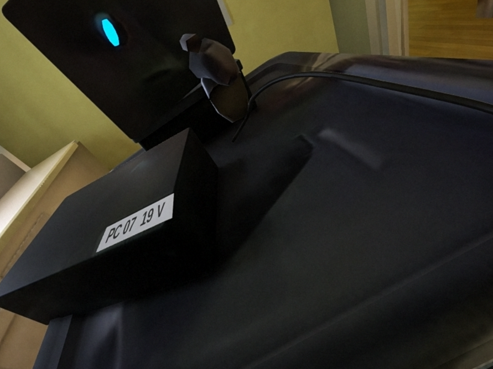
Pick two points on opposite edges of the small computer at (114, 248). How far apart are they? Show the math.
Actual size: about 22.7 cm
Opposite edges: (6, 310), (217, 190)
Size in the image = sqrt((217 - 6)^2 + (310 - 190)^2) = 243 px
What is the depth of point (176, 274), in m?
0.186
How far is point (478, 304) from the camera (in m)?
0.096
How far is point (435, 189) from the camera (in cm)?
14.5
